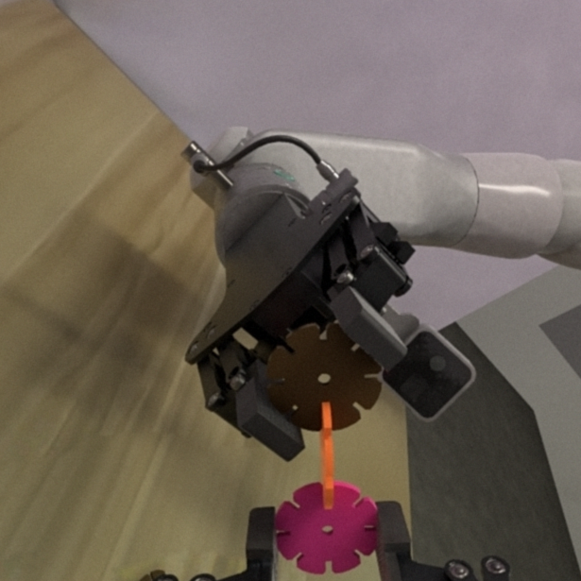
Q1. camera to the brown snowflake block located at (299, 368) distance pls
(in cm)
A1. 15.1 cm

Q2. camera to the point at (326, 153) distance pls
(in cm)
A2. 35.3 cm

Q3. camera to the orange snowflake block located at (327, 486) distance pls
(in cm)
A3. 14.5 cm

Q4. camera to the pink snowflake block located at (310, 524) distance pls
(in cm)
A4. 16.5 cm

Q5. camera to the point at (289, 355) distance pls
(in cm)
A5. 15.0 cm

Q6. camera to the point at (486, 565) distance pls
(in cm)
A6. 14.2 cm

